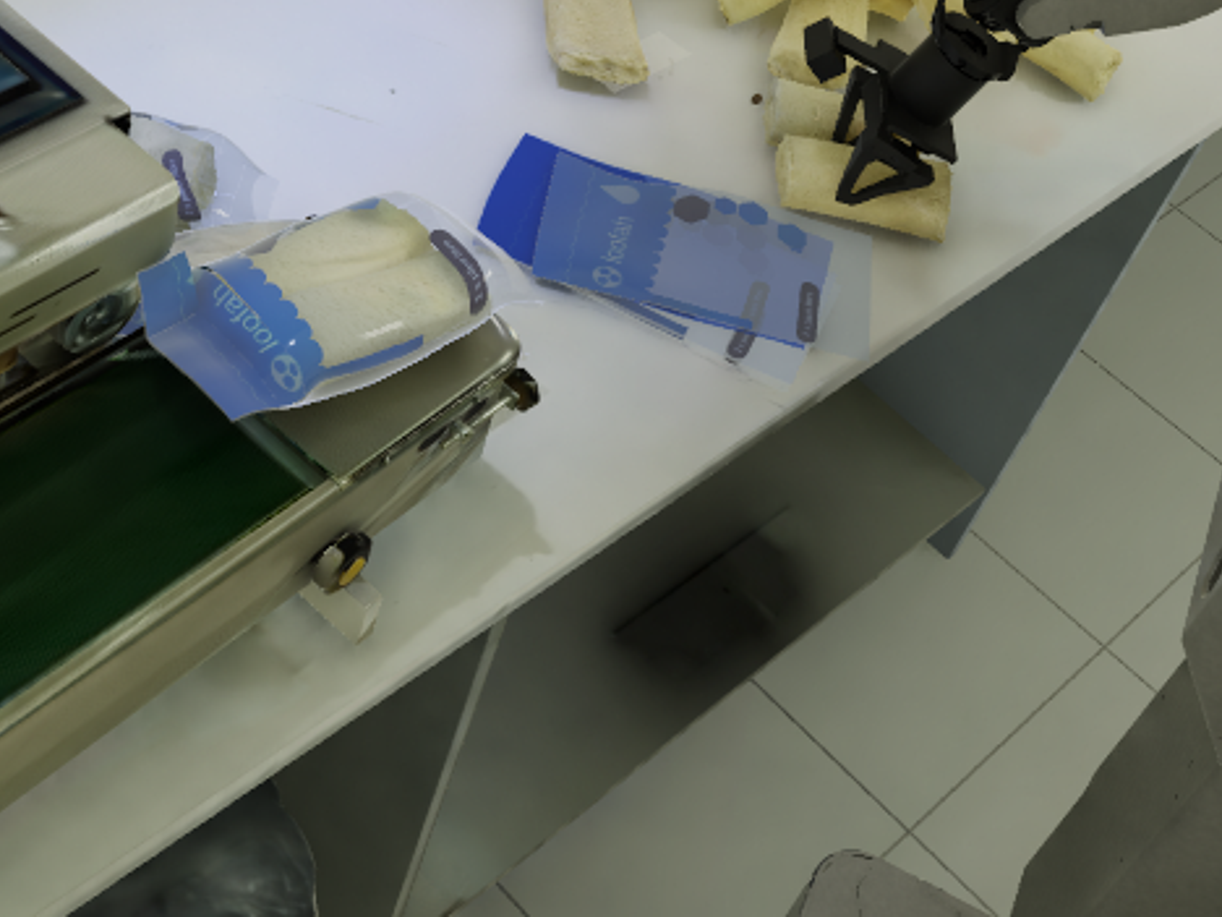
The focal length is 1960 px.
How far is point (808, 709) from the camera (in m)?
2.232
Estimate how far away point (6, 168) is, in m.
1.024
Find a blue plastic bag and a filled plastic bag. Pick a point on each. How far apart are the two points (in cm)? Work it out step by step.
Blue plastic bag: at (698, 246), depth ≈ 149.5 cm
Filled plastic bag: at (416, 280), depth ≈ 111.5 cm
Gap in the image plane ≈ 18.3 cm
Depth gap = 149.5 - 111.5 = 38.0 cm
Total distance = √(gap in the image plane² + depth gap²) = √(18.3² + 38.0²) = 42.2 cm
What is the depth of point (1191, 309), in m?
2.887
